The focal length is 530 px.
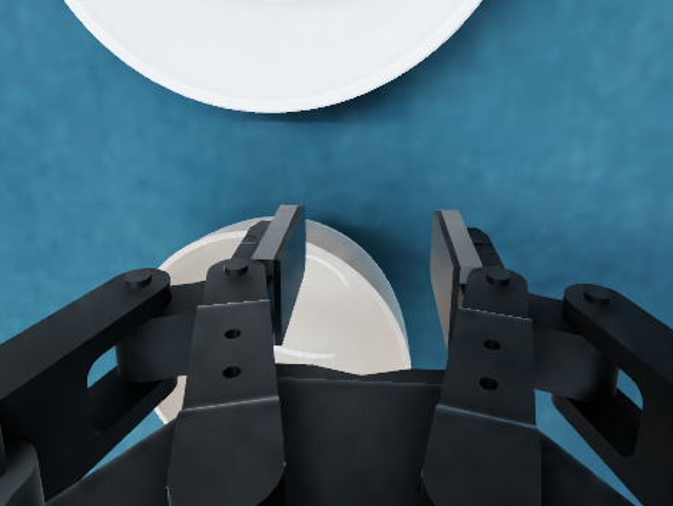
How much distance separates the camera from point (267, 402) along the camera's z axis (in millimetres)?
71

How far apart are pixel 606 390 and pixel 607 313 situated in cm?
1.6

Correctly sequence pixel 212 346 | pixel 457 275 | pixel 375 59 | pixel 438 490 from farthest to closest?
1. pixel 375 59
2. pixel 457 275
3. pixel 212 346
4. pixel 438 490

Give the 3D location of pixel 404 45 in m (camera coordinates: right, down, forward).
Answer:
(0.027, -0.081, 0.192)

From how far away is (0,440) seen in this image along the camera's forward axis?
80mm

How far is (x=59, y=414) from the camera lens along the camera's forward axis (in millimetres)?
94

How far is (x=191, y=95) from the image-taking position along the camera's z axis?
0.215 m

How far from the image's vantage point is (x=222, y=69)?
0.216 meters

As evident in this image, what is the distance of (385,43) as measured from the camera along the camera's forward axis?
0.197m

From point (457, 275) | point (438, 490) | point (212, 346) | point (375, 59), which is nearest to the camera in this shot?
point (438, 490)

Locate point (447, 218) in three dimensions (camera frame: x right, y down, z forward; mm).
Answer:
(31, -11, 144)

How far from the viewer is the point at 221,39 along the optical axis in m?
0.219

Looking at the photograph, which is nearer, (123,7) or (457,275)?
(457,275)

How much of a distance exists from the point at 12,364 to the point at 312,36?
169 mm

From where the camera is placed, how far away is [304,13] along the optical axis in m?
0.214

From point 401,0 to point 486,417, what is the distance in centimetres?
17.5

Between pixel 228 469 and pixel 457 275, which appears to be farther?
pixel 457 275

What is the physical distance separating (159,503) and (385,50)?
0.561ft

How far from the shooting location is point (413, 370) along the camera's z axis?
0.091 meters

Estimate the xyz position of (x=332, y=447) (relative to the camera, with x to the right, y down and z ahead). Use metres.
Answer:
(0.000, 0.024, 0.076)

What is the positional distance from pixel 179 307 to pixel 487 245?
0.076 meters

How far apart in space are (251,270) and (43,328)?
0.125 feet

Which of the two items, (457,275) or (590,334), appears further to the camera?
(457,275)
